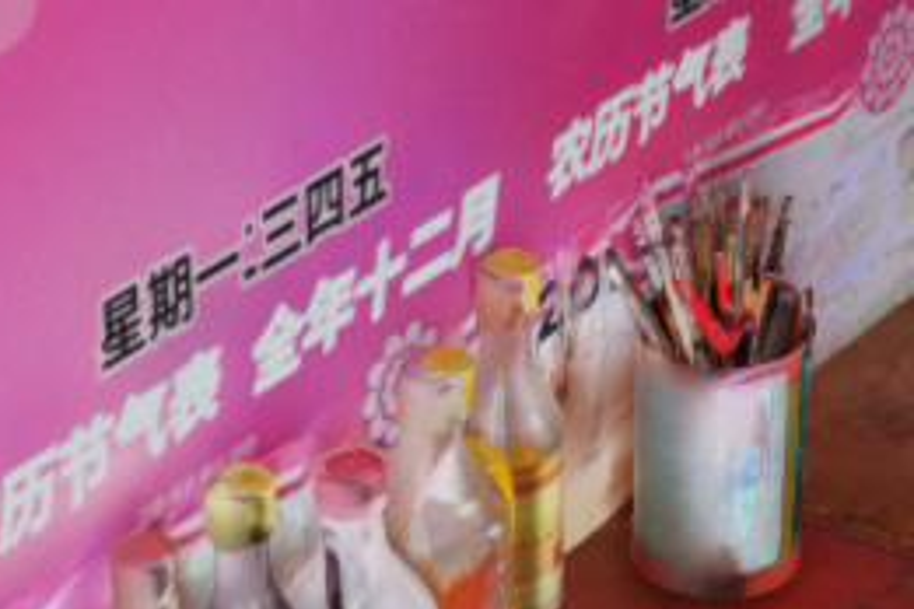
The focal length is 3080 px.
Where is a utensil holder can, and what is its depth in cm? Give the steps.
Location: (726, 442)
Opposite edges: (723, 193), (723, 598)
Size in the image = 598 - 193 = 405 px
True size ≈ 24.5 cm
Depth = focal length · true size / size in the image = 3080 · 24.5 / 405 = 186.3 cm
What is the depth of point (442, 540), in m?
1.64
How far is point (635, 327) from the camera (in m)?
1.78
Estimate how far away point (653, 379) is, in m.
1.77
